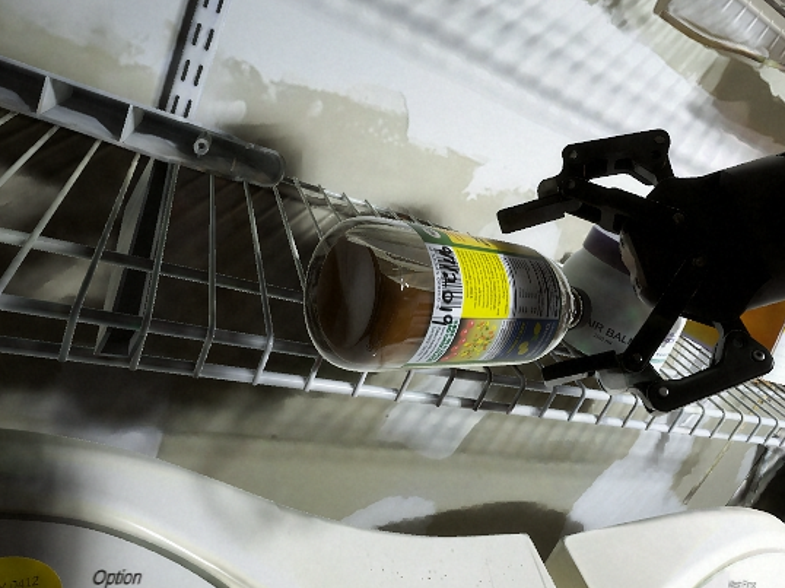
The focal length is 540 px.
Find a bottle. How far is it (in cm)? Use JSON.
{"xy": [396, 294], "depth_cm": 21.6}
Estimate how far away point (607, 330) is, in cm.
39.0
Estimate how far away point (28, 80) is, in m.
0.41
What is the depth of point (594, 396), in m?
0.36
